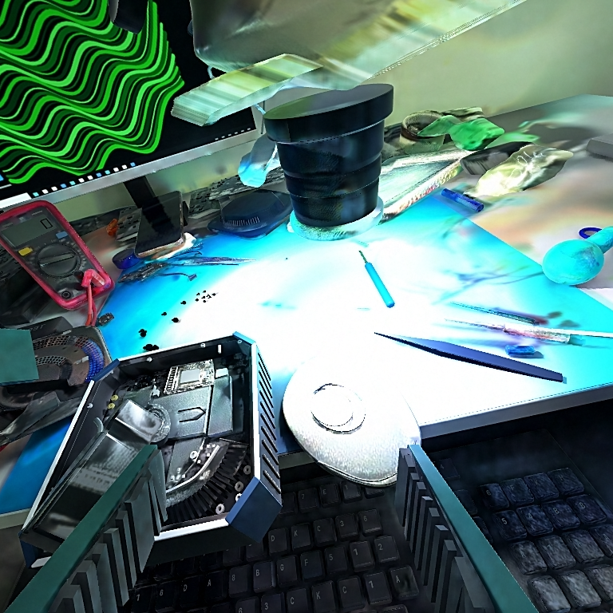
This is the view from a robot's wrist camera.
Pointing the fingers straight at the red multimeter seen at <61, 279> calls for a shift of 11.1 inches to the left and 1.5 inches up.
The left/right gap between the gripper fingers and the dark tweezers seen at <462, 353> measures 5.0 inches to the right.
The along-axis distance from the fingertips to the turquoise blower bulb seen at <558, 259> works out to 6.0 inches.
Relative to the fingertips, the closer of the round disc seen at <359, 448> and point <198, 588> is the round disc seen at <359, 448>.
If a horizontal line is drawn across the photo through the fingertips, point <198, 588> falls below it.
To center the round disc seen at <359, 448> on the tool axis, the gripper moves 1.7 inches to the right and 1.7 inches down.
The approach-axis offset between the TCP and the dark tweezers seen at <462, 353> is 4.5 inches.
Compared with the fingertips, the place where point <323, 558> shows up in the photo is lower.
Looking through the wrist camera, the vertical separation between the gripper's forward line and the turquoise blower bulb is 2.7 inches up.
